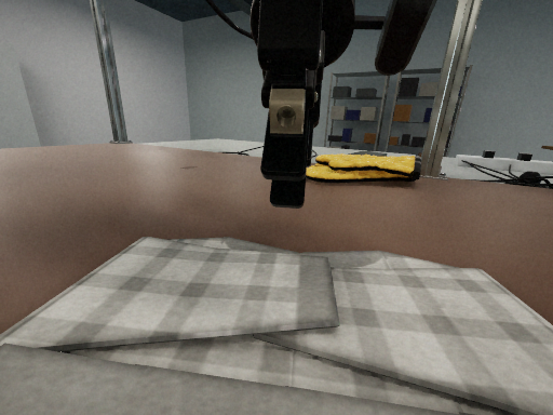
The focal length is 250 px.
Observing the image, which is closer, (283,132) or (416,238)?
(283,132)

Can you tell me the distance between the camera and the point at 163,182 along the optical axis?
17.71 inches

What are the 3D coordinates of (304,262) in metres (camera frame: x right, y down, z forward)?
(0.020, 0.040, 0.180)

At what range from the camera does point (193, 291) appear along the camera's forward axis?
152 mm

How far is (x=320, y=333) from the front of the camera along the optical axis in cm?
12.6

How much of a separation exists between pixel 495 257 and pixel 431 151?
1.369ft

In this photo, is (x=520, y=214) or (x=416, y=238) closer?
(x=416, y=238)

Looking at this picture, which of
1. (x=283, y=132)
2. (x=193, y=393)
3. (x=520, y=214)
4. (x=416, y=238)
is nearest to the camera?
(x=193, y=393)

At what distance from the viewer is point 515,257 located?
229 millimetres

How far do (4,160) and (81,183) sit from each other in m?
0.370

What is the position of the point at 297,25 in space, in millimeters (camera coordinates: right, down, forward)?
(9, -77, 104)

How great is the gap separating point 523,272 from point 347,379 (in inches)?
7.92

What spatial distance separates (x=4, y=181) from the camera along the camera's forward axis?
1.367 ft

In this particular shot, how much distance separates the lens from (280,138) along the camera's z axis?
0.121 m

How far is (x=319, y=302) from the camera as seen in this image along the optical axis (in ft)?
0.457

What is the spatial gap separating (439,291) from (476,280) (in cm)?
3.9

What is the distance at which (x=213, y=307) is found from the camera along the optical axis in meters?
0.138
